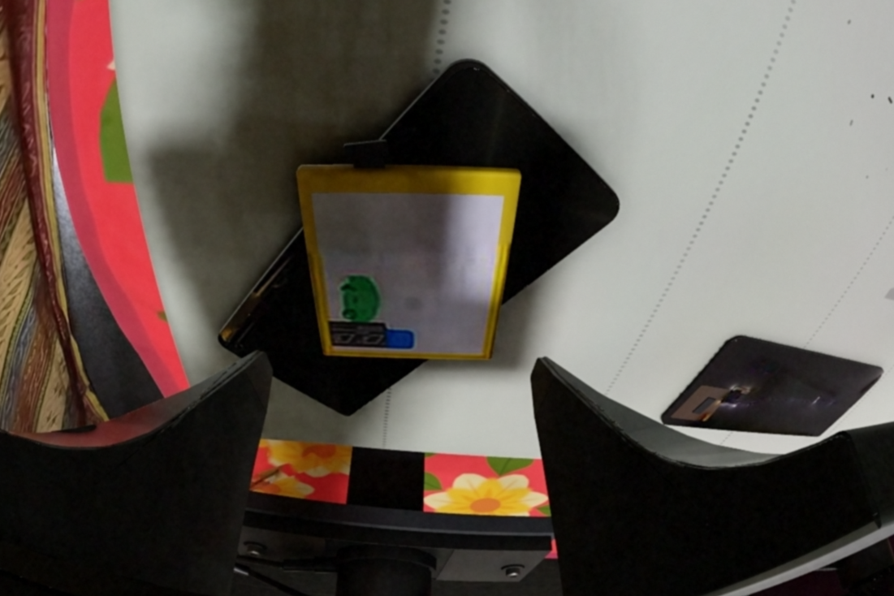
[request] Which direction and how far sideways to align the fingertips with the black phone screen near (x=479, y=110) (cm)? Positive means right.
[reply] +2.2
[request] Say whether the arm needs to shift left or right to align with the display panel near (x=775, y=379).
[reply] right
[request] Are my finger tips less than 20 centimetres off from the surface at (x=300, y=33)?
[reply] yes
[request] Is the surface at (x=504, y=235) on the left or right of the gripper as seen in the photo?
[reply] right
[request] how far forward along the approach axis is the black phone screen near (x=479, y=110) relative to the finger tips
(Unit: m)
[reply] 0.042
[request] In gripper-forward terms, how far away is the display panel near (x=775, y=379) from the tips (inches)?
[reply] 1.0
